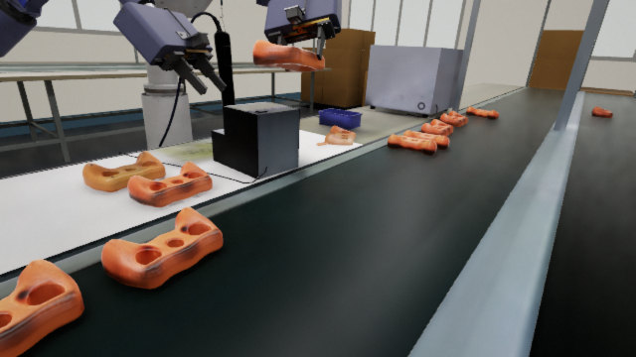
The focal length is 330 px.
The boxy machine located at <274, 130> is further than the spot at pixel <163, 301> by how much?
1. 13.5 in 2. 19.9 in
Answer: 1.
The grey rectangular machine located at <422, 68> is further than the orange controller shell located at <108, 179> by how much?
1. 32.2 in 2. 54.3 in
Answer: 1.
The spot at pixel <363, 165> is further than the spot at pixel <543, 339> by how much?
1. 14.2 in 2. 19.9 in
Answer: 2.
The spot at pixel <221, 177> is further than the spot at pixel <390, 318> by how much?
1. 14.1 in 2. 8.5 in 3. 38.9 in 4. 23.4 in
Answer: 1.
